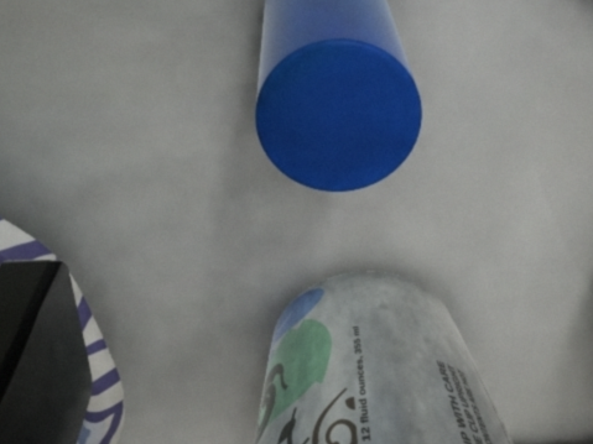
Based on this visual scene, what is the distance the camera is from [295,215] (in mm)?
215

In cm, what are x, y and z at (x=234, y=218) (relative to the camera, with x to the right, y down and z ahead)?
(-1.8, -0.1, 21.6)

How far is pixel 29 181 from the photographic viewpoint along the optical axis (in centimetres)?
20.8

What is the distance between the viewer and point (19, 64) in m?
0.190

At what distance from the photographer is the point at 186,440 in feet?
0.879

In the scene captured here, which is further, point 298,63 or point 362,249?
point 362,249

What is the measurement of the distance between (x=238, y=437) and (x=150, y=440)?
32mm

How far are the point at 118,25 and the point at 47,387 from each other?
12.8 cm

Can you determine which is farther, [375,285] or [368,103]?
[375,285]

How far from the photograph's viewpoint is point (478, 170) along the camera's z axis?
207mm

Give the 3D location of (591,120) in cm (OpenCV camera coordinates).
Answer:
(7.8, -2.7, 19.9)

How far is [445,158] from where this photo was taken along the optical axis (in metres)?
0.205

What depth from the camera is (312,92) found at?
0.129 meters

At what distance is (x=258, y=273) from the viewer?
227 mm

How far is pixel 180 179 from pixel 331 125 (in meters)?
0.085

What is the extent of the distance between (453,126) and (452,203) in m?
0.024

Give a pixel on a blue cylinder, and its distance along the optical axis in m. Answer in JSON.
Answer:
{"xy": [334, 109], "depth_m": 0.131}

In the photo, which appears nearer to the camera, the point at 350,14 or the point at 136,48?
the point at 350,14
